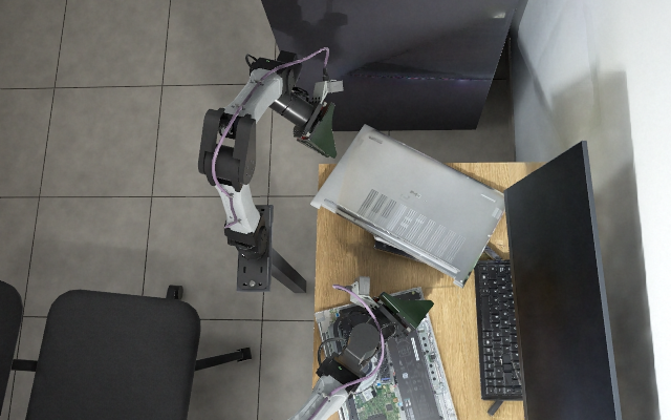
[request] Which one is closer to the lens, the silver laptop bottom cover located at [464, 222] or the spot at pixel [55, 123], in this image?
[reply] silver laptop bottom cover located at [464, 222]
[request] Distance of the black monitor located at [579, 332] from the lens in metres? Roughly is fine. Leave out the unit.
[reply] 1.1
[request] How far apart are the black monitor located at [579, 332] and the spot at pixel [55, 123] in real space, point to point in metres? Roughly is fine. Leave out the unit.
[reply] 2.1
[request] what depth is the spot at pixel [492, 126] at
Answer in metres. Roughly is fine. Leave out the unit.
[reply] 2.3
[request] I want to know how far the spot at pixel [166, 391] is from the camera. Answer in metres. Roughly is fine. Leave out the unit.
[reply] 1.7
